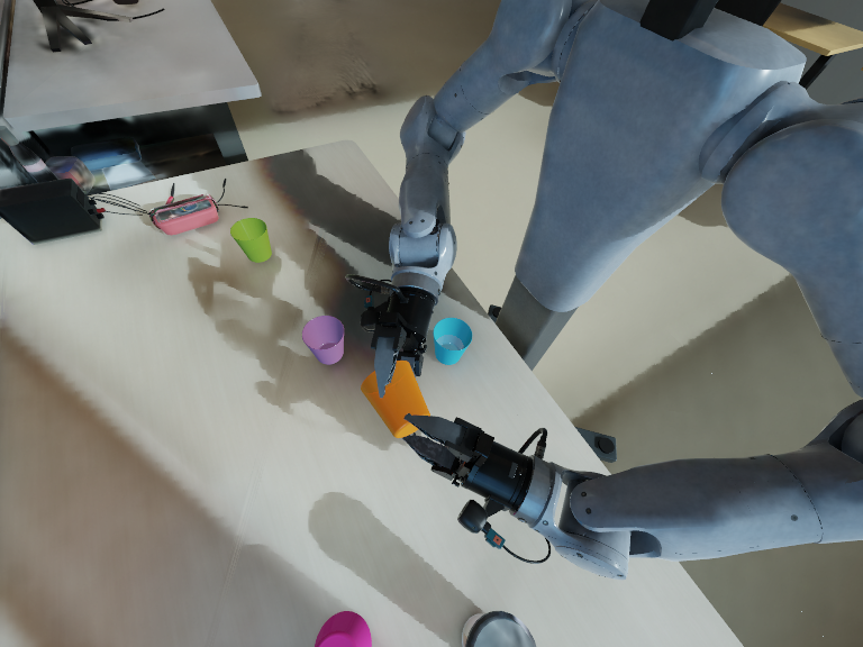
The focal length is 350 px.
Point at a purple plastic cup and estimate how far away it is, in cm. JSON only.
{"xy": [325, 333], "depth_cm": 71.0}
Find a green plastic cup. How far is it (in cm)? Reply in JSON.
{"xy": [256, 230], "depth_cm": 83.1}
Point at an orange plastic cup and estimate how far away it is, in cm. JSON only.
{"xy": [394, 410], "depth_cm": 44.0}
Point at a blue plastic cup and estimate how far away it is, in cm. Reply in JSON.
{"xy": [453, 339], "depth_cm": 72.7}
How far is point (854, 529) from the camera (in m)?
0.320
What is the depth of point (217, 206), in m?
0.904
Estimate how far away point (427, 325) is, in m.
0.510
